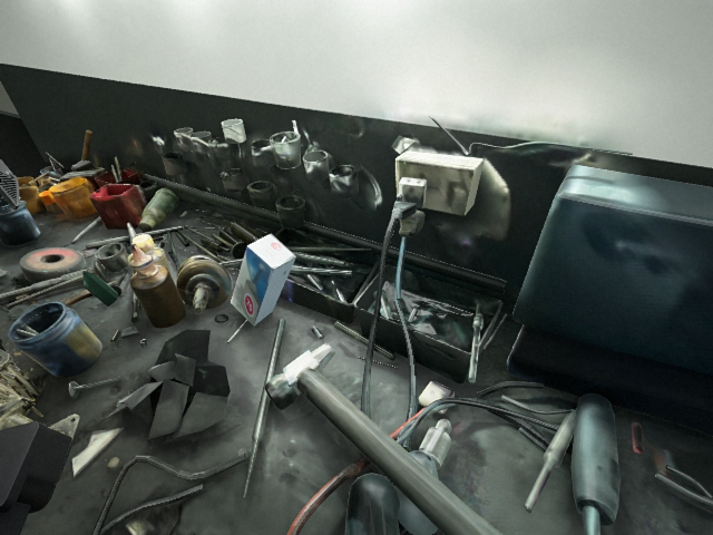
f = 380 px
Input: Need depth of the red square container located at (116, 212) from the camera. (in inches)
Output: 34 in
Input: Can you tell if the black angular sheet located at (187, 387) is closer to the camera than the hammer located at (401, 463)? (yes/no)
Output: No
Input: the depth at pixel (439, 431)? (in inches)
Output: 16 in
